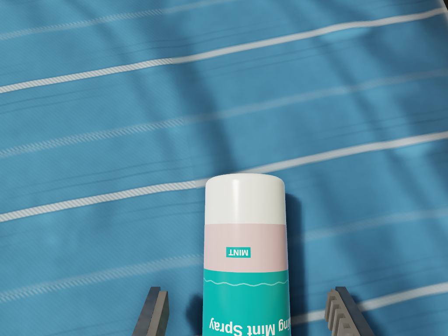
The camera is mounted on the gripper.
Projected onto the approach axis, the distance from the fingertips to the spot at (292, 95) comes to 6.9 cm.
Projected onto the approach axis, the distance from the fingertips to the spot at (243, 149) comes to 5.4 cm.
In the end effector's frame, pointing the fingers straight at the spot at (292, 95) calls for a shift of 2.7 cm right and 7.1 cm up.
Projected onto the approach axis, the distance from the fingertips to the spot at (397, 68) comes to 7.7 cm.
